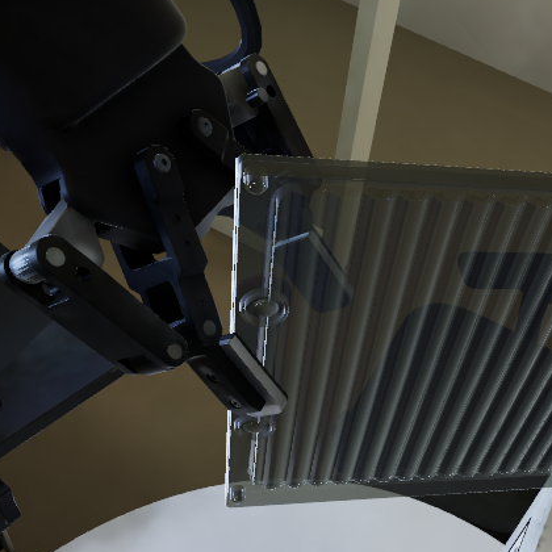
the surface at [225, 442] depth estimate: 1905 millimeters
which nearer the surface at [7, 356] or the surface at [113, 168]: The surface at [113, 168]
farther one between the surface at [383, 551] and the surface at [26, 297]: The surface at [383, 551]
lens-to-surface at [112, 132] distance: 263 millimeters
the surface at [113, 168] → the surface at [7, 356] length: 698 millimeters
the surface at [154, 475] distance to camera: 1829 millimeters
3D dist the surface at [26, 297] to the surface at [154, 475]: 1659 millimeters
